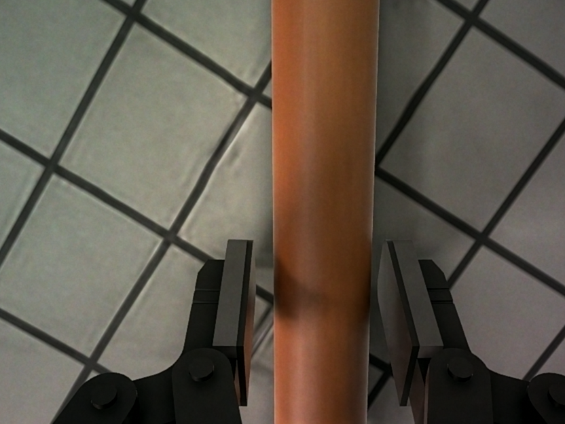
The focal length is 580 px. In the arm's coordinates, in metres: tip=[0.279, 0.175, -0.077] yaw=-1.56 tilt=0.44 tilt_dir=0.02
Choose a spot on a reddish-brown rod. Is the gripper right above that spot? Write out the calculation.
Reddish-brown rod: pixel (342, 54)
Going straight down, the gripper lands at: (315, 263)
Gap right in the picture ≈ 0.004 m
Gap up in the picture ≈ 0.057 m
Picture right, in the arm's axes = (cos(yaw), sin(yaw)) = (cos(-1.56), sin(-1.56)) = (0.011, -1.000)
Picture up, in the arm's axes = (-sin(yaw), cos(yaw)) = (1.000, 0.011)
Move = gap right · picture right + gap up · picture up = 0.004 · (0.011, -1.000) + 0.057 · (1.000, 0.011) = (0.057, -0.003) m
Goal = tip + move = (0.279, 0.175) + (0.057, -0.003) = (0.336, 0.172) m
Distance to move = √(0.057² + (-0.003)²) = 0.057 m
Lined up (within 0.02 m)? 0.057 ≥ 0.02, so no
